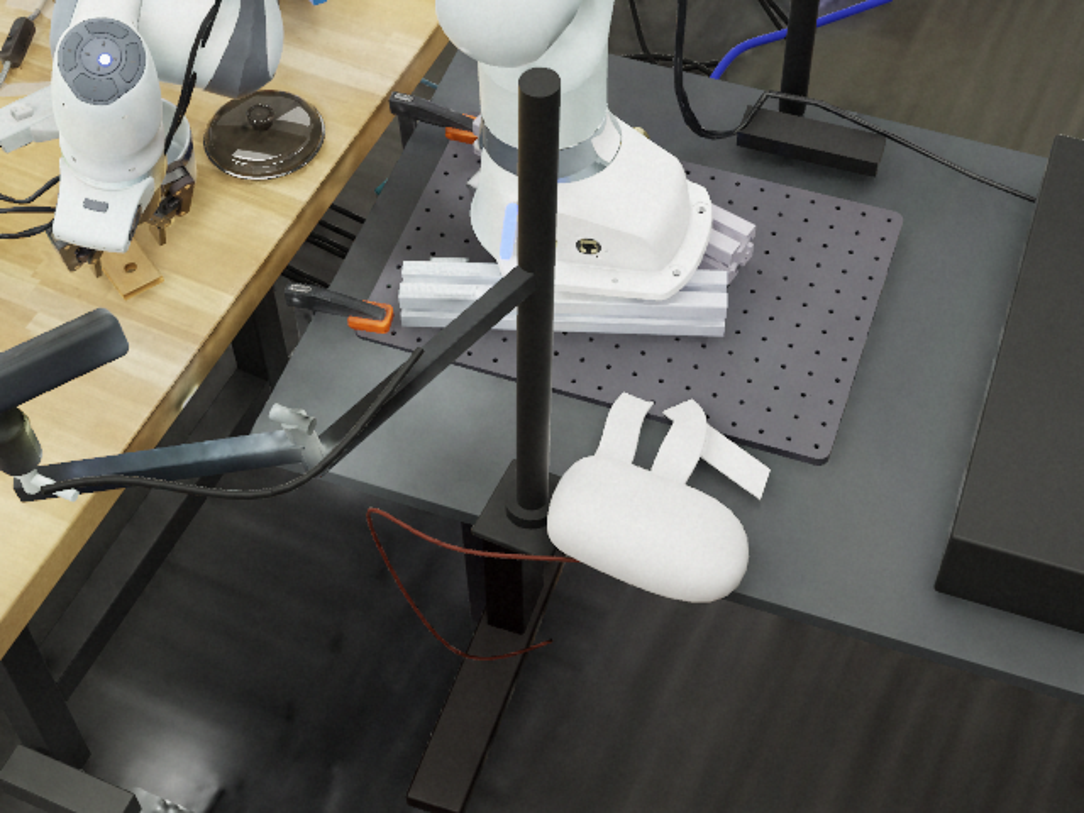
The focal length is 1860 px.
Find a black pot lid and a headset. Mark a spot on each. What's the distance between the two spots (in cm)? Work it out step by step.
Black pot lid: pixel (261, 143), depth ≈ 187.8 cm
Headset: pixel (593, 519), depth ≈ 154.1 cm
Gap across the image ≈ 48.5 cm
Depth gap = 187.8 − 154.1 = 33.7 cm
Distance = √(gap across the image² + depth gap²) = √(48.5² + 33.7²) = 59.1 cm
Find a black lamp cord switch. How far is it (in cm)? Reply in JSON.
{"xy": [21, 29], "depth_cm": 198.1}
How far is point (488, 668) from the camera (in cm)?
230.0
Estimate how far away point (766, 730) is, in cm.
233.8
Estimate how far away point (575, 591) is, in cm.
246.2
